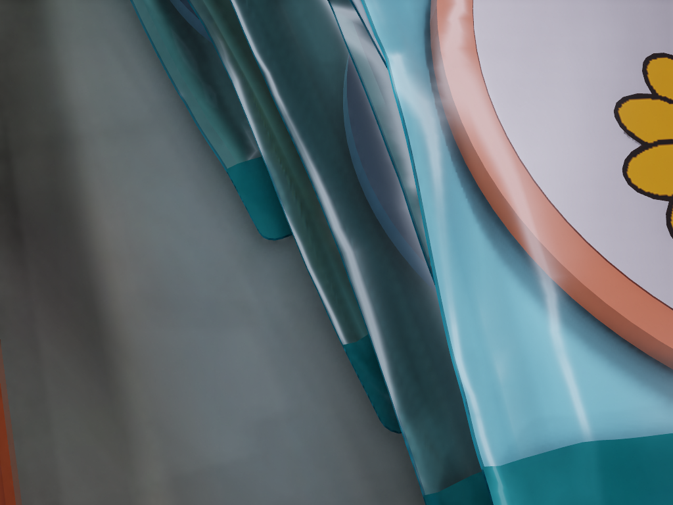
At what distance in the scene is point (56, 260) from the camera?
366 mm

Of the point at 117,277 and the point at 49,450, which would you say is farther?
the point at 117,277

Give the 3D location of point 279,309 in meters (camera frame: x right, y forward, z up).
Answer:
(-0.013, 0.355, -0.013)

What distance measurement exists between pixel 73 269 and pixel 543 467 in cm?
16.9

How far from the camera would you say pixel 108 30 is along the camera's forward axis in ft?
1.37

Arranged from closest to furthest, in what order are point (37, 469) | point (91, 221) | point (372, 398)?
1. point (372, 398)
2. point (37, 469)
3. point (91, 221)

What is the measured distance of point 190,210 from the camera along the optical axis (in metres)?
0.38

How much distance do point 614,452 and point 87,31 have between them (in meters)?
0.24

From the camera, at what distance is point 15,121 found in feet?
1.30

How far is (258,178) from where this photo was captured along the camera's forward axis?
355mm

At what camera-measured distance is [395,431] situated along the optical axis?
11.95 inches

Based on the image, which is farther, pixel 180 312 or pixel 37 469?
pixel 180 312

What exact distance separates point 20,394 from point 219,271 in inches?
2.08

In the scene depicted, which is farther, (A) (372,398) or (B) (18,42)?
(B) (18,42)

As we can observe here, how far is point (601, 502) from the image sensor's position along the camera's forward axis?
8.66 inches

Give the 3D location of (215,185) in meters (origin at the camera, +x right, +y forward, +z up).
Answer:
(-0.029, 0.380, 0.016)

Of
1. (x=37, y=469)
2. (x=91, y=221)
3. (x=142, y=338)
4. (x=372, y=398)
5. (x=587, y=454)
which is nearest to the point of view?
(x=587, y=454)

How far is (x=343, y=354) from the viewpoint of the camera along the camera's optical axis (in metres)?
0.35

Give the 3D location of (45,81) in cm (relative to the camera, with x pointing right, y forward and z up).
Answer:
(-7.4, 40.5, 4.3)

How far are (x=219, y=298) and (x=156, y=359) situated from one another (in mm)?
21

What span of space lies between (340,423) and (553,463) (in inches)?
4.60

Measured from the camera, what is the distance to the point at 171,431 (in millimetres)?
335

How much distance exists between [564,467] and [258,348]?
0.447 ft
